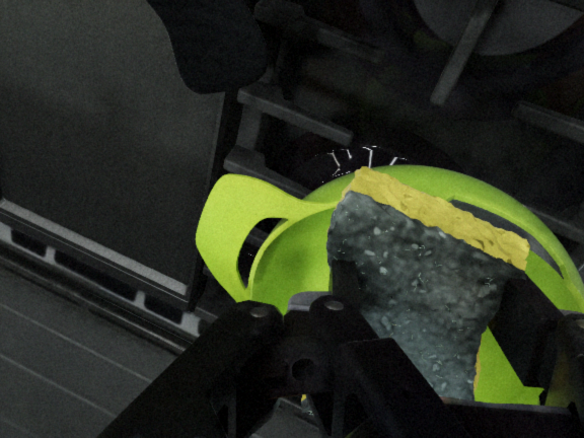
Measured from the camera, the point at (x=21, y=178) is 0.46 metres away.
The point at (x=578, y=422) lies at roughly 0.09 metres from the camera.
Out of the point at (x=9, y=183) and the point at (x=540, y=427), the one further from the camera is the point at (x=9, y=183).
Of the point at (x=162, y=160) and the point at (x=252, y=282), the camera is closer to the point at (x=252, y=282).
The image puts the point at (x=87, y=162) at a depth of 0.42 metres.
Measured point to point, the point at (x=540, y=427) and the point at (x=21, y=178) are 0.49 metres apart.
